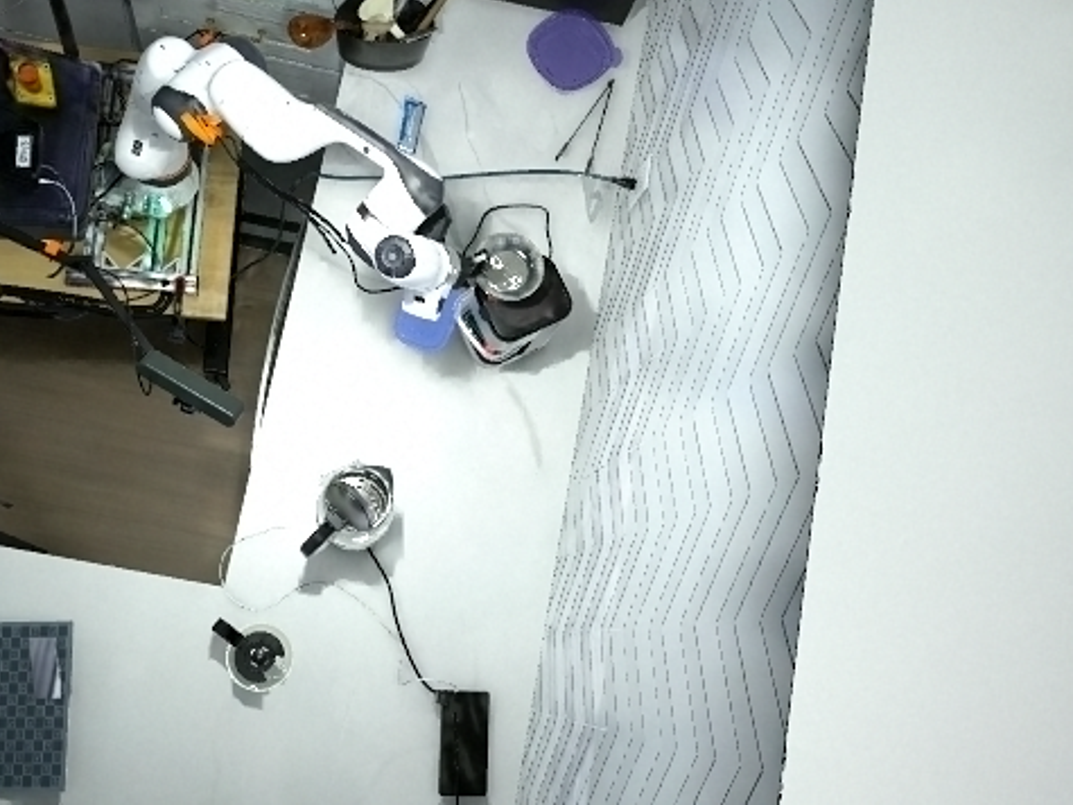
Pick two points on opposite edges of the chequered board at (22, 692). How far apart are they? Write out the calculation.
Physical span ≈ 30.0 cm
Opposite edges: (17, 791), (27, 622)
Span in pixels = sqrt((27 - 17)^2 + (791 - 622)^2) = 169 px
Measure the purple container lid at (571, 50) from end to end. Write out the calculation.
Physical span ≈ 17.7 cm
Opposite edges: (549, 16), (592, 81)
Span in pixels = sqrt((592 - 549)^2 + (81 - 16)^2) = 78 px
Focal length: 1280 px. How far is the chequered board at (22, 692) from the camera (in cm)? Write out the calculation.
Depth = focal length * physical span / span in pixels = 1280 * 30.0 / 169 = 227.2 cm
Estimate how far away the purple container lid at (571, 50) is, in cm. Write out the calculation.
Depth = focal length * physical span / span in pixels = 1280 * 17.7 / 78 = 290.5 cm
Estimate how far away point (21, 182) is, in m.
2.557
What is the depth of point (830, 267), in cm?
138.0
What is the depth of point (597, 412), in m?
2.490
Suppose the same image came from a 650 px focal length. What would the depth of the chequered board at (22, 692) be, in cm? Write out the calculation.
Depth = focal length * physical span / span in pixels = 650 * 30.0 / 169 = 115.4 cm
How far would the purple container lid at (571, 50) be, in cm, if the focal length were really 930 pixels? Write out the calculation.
Depth = focal length * physical span / span in pixels = 930 * 17.7 / 78 = 211.0 cm
